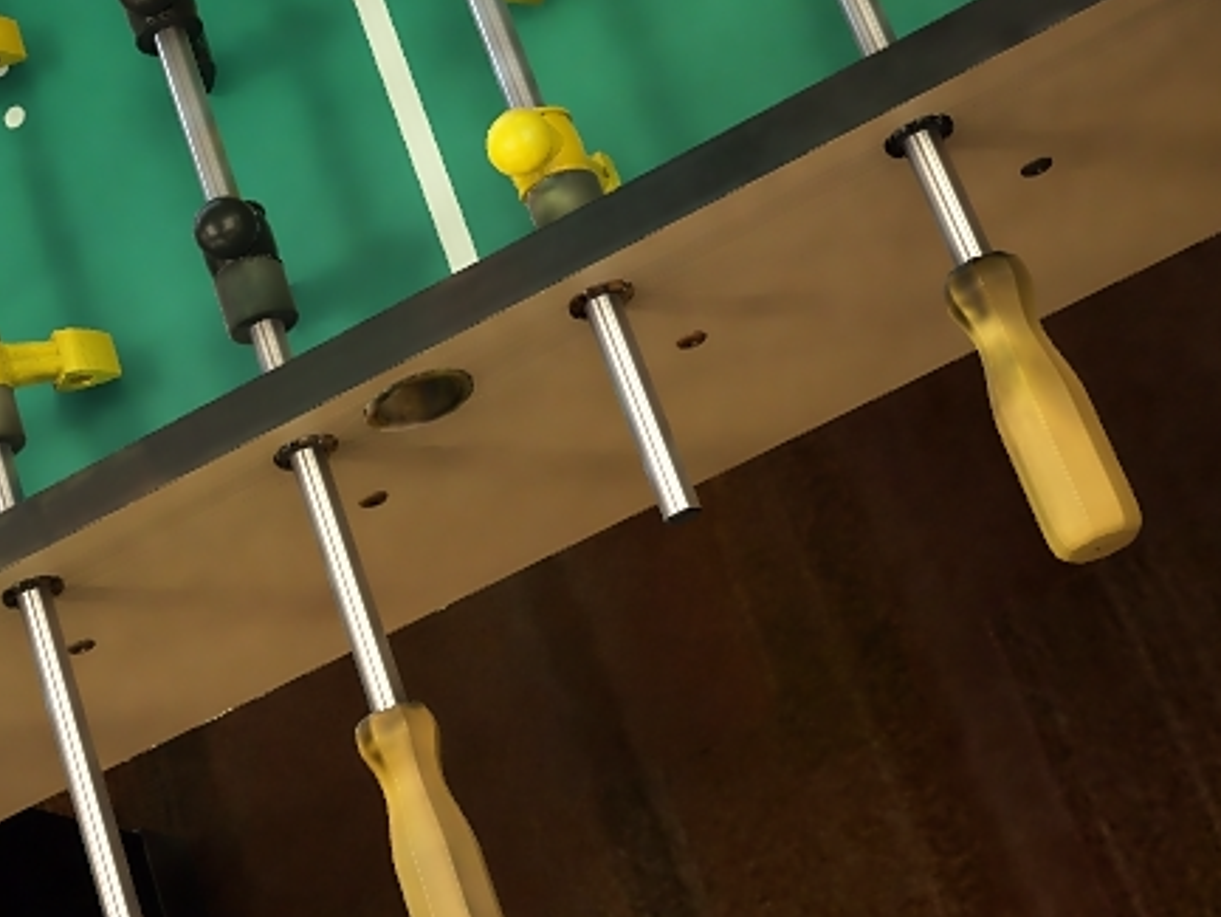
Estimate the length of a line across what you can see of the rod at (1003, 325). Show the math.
Real span ≈ 18.8 cm
Endpoints: (918, 133), (1106, 555)
Span in pixels = √((1106 - 918)² + (555 - 133)²) = 462 px
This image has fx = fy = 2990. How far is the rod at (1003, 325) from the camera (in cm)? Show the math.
Depth = focal length · real span / span in pixels = 2990 · 18.8 / 462 = 121.7 cm
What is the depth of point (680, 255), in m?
1.243
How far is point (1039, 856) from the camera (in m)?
1.917
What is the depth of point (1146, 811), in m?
1.893
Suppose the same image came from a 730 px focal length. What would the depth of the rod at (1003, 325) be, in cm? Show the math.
Depth = focal length · real span / span in pixels = 730 · 18.8 / 462 = 29.7 cm
